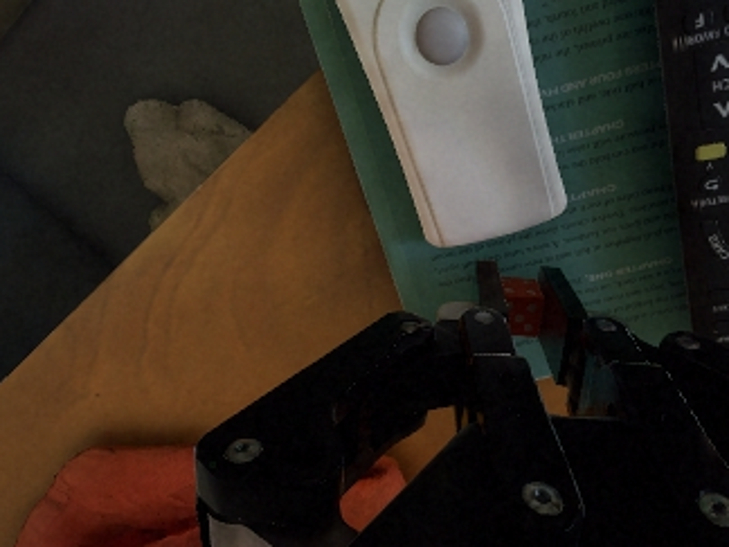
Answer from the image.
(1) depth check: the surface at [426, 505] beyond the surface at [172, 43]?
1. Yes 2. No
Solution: 2.
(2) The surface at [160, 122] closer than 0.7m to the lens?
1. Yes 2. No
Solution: 1.
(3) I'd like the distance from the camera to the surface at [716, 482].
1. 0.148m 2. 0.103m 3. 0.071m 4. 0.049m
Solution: 3.
